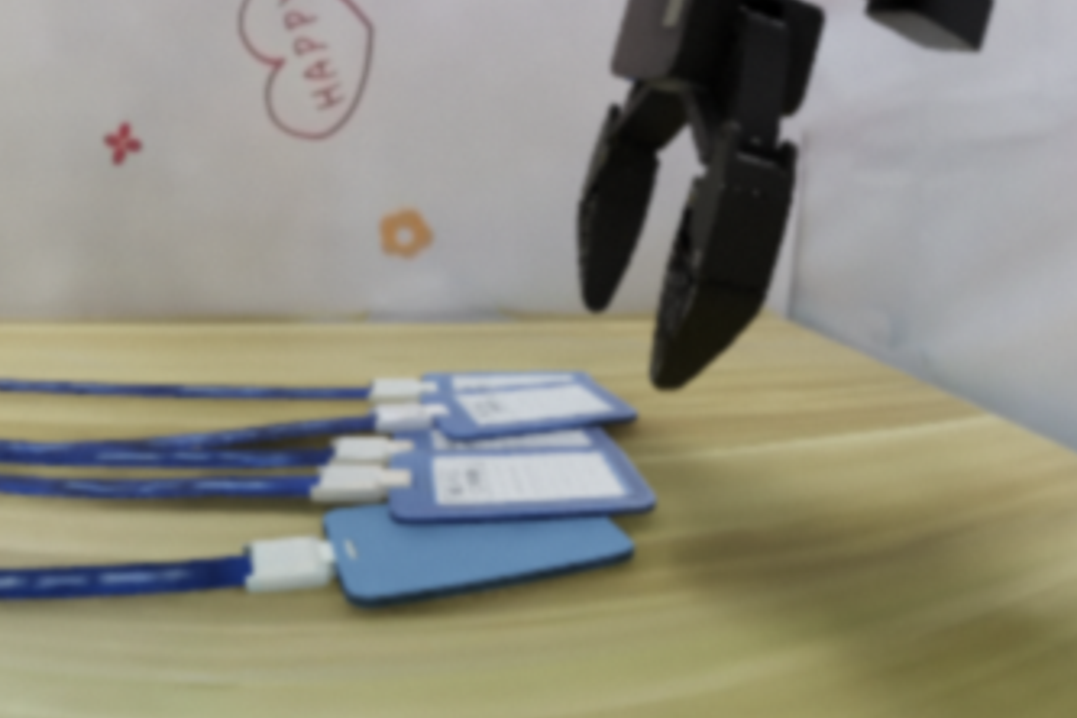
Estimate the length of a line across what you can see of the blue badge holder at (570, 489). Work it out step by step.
Physical size ≈ 10.9 cm
Opposite edges: (388, 489), (643, 480)
Apparent size = sqrt((643 - 388)^2 + (489 - 480)^2) = 255 px
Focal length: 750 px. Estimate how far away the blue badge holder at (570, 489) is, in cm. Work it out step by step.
Distance = focal length * physical size / apparent size = 750 * 10.9 / 255 = 32.1 cm
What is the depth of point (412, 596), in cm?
22.9
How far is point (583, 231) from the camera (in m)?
0.361
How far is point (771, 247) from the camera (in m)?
0.240
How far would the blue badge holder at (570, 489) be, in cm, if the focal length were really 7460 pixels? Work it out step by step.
Distance = focal length * physical size / apparent size = 7460 * 10.9 / 255 = 318.9 cm
